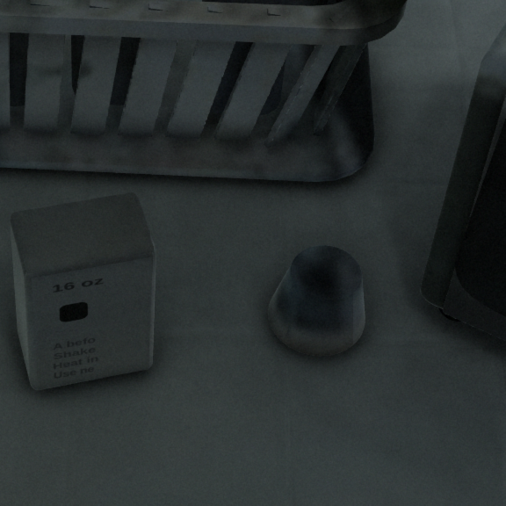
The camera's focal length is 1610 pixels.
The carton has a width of seven centimetres.
